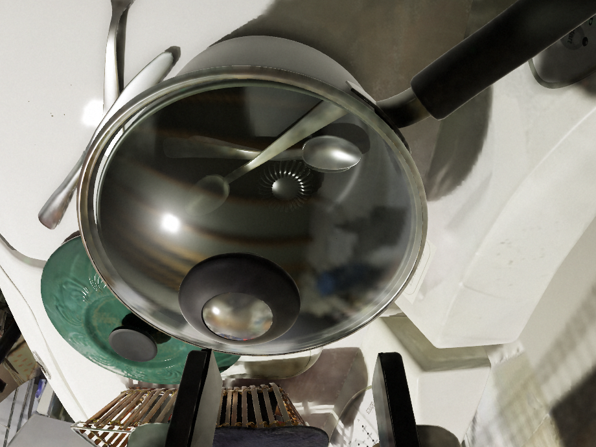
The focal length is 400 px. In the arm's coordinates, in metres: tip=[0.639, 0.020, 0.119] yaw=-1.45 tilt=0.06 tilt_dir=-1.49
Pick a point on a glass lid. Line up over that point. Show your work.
Glass lid: pixel (277, 186)
Where the gripper would land: (292, 236)
Gap right in the image ≈ -0.005 m
Gap up in the image ≈ 0.023 m
Image right, in the arm's axes = (cos(yaw), sin(yaw)) = (cos(-1.45), sin(-1.45)) = (0.121, -0.993)
Image up, in the arm's axes = (-sin(yaw), cos(yaw)) = (0.993, 0.121)
Move = gap right × image right + gap up × image up = -0.005 × (0.121, -0.993) + 0.023 × (0.993, 0.121) = (0.022, 0.008) m
Goal = tip + move = (0.639, 0.020) + (0.022, 0.008) = (0.661, 0.028) m
Length of the move = √(0.022² + 0.008²) = 0.023 m
Lined up to begin with (within 0.02 m)? 0.023 ≥ 0.02, so no
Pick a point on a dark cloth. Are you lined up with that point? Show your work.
Dark cloth: pixel (226, 441)
Where the gripper would land: (292, 236)
Gap right in the image ≈ -0.083 m
Gap up in the image ≈ -0.328 m
Image right, in the arm's axes = (cos(yaw), sin(yaw)) = (cos(-1.45), sin(-1.45)) = (0.121, -0.993)
Image up, in the arm's axes = (-sin(yaw), cos(yaw)) = (0.993, 0.121)
Move = gap right × image right + gap up × image up = -0.083 × (0.121, -0.993) + (-0.328) × (0.993, 0.121) = (-0.336, 0.043) m
Goal = tip + move = (0.639, 0.020) + (-0.336, 0.043) = (0.303, 0.063) m
Length of the move = √((-0.336)² + 0.043²) = 0.339 m
Lined up (within 0.02 m)? 0.339 ≥ 0.02, so no
